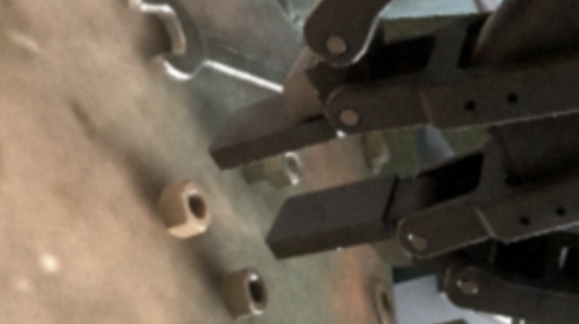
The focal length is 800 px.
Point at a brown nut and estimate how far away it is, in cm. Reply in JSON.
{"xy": [191, 204], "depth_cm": 24.0}
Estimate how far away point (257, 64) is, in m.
0.314
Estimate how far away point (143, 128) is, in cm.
23.8
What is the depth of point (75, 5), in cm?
22.6
